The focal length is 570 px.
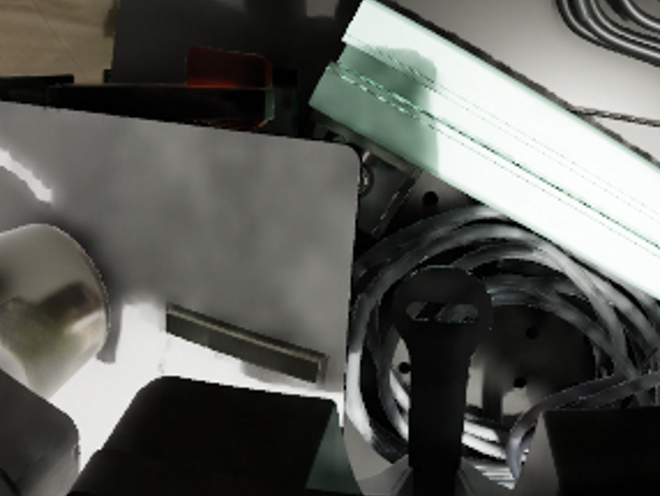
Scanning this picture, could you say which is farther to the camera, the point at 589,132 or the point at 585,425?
the point at 589,132

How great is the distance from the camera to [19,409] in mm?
124

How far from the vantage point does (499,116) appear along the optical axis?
0.529 ft

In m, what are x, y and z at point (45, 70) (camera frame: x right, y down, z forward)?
(-0.372, -0.206, 0.638)

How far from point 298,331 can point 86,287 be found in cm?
7.8

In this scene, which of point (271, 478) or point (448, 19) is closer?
point (271, 478)

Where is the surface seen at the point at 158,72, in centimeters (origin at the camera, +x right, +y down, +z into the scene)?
(-7.8, -7.3, 23.4)

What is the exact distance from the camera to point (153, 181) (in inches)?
7.34

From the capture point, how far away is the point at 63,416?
0.129 meters

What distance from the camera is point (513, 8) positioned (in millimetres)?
195

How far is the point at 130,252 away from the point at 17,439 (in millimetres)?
93

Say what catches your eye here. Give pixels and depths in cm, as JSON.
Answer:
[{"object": "dark strap", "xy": [428, 356], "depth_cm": 11.8}]

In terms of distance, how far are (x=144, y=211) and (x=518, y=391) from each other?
16.9 centimetres

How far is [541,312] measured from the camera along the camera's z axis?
0.723ft

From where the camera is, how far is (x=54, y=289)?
177 mm

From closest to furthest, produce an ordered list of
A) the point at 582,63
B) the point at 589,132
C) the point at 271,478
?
the point at 271,478, the point at 589,132, the point at 582,63

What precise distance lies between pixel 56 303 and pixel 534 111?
0.166 meters

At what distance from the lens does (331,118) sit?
0.176 m
